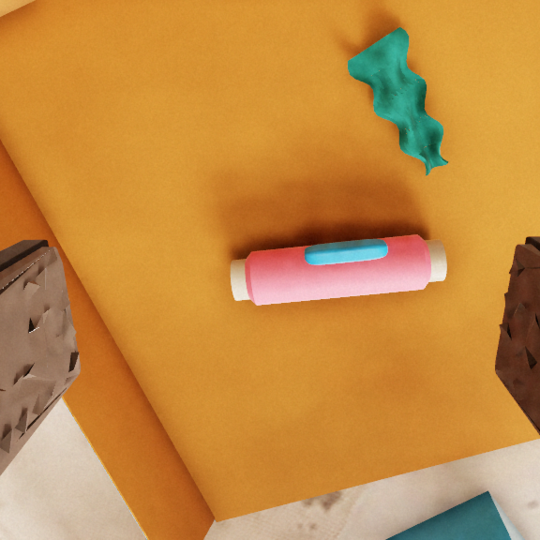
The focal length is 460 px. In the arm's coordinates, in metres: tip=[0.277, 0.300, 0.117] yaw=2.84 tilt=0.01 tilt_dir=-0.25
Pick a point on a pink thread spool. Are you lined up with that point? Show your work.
Pink thread spool: pixel (353, 271)
Where the gripper would land: (291, 216)
Gap right in the picture ≈ 0.017 m
Gap up in the picture ≈ -0.011 m
Picture right, in the arm's axes = (cos(yaw), sin(yaw)) = (cos(2.84), sin(2.84)) = (-0.955, 0.297)
Picture up, in the arm's axes = (-sin(yaw), cos(yaw)) = (-0.297, -0.955)
Move = gap right * picture right + gap up * picture up = 0.017 * (-0.955, 0.297) + (-0.011) * (-0.297, -0.955) = (-0.013, 0.016) m
New position = tip + move = (0.277, 0.300) + (-0.013, 0.016) = (0.264, 0.316) m
Length of the move = sqrt((-0.013)^2 + 0.016^2) = 0.021 m
Lined up (within 0.02 m)? 0.021 >= 0.02, so no
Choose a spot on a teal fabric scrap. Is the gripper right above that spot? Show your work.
Teal fabric scrap: pixel (384, 70)
Where the gripper would land: (291, 216)
Gap right in the picture ≈ 0.025 m
Gap up in the picture ≈ 0.041 m
Picture right, in the arm's axes = (cos(yaw), sin(yaw)) = (cos(2.84), sin(2.84)) = (-0.955, 0.297)
Picture up, in the arm's axes = (-sin(yaw), cos(yaw)) = (-0.297, -0.955)
Move = gap right * picture right + gap up * picture up = 0.025 * (-0.955, 0.297) + 0.041 * (-0.297, -0.955) = (-0.036, -0.032) m
New position = tip + move = (0.277, 0.300) + (-0.036, -0.032) = (0.241, 0.268) m
Length of the move = sqrt((-0.036)^2 + (-0.032)^2) = 0.048 m
Lined up (within 0.02 m)? 0.048 >= 0.02, so no
